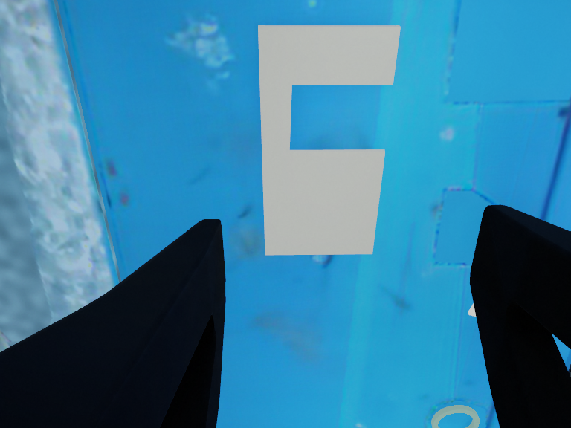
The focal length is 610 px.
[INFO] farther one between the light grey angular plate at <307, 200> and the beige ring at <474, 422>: The beige ring.
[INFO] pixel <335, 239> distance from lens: 10.1 cm.
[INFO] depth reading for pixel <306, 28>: 8.1 cm.
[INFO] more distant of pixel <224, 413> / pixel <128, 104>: Pixel <224, 413>.
